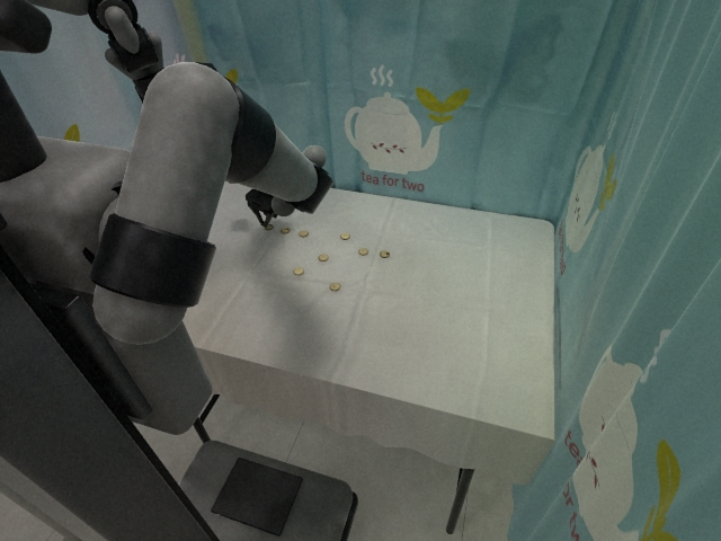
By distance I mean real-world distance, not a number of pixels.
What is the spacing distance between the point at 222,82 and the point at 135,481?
0.533m

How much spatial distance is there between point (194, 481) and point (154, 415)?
733mm

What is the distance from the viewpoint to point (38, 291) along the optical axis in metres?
0.455

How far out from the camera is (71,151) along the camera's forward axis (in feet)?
1.423

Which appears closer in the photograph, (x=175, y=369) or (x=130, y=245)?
(x=130, y=245)

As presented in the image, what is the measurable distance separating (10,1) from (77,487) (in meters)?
0.482

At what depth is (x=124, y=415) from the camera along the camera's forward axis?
1.867 ft

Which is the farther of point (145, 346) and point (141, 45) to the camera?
point (141, 45)

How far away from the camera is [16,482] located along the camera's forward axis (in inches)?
19.25

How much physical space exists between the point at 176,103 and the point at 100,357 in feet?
0.984

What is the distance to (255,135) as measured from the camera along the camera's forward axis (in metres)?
0.423

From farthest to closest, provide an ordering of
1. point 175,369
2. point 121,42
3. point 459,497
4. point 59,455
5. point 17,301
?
point 459,497 > point 121,42 > point 175,369 > point 59,455 > point 17,301

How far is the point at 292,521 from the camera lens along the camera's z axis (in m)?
1.129

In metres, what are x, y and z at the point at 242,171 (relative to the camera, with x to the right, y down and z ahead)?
(-0.118, -0.099, 0.444)

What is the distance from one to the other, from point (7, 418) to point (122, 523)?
0.892ft

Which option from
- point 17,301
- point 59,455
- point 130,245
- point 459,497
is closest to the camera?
point 130,245

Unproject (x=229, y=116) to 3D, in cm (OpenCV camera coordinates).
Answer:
(-11.5, -13.5, 38.8)

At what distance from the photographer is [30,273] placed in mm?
461

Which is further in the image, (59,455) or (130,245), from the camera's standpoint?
(59,455)

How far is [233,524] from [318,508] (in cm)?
21.6

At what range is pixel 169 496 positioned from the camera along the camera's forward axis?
0.686m

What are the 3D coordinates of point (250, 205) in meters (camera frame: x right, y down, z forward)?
(-0.257, -0.152, 1.037)

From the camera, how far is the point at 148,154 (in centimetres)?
36.8
